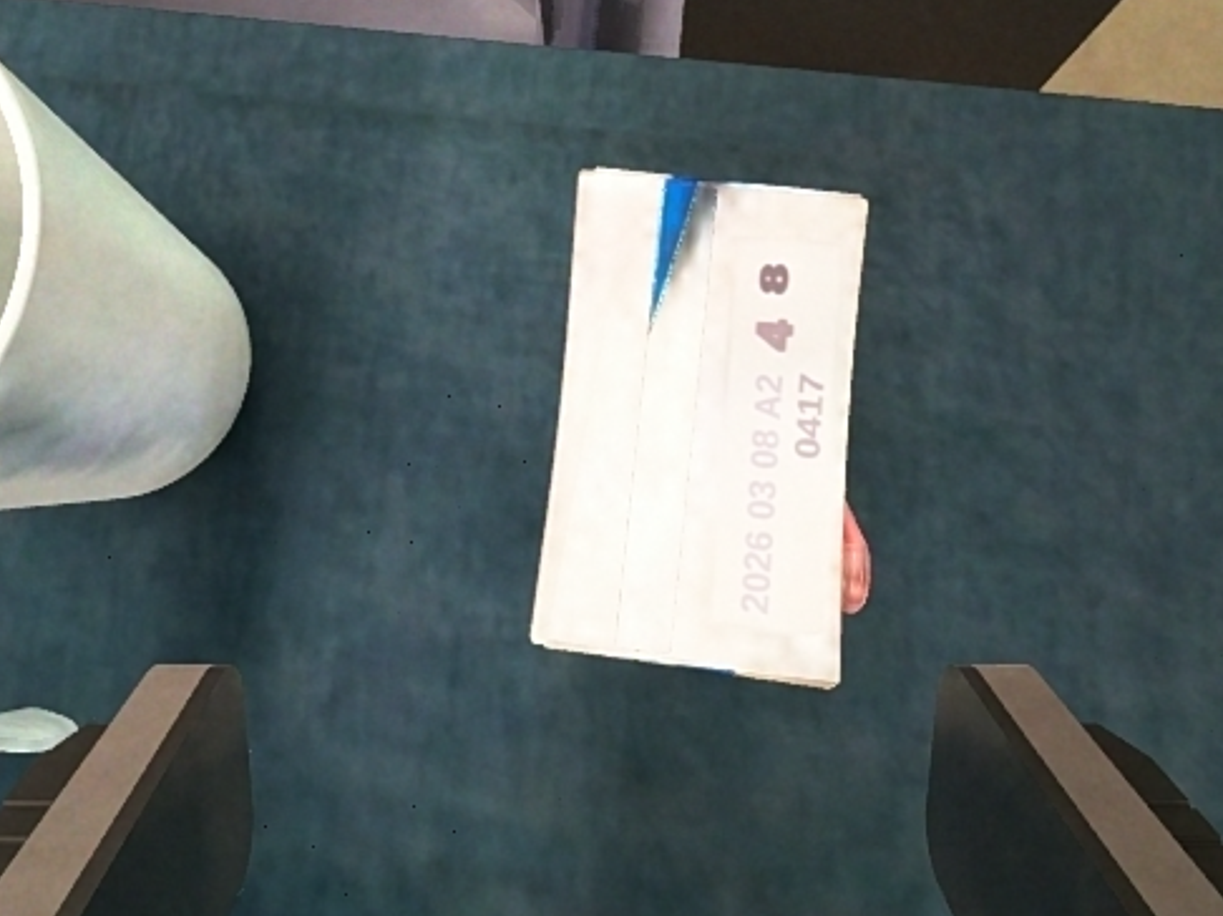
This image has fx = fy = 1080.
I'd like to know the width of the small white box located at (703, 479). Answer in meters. 0.037 m
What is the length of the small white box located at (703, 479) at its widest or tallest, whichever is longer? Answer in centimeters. 6.3 cm
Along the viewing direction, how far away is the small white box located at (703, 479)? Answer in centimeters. 13.9 cm
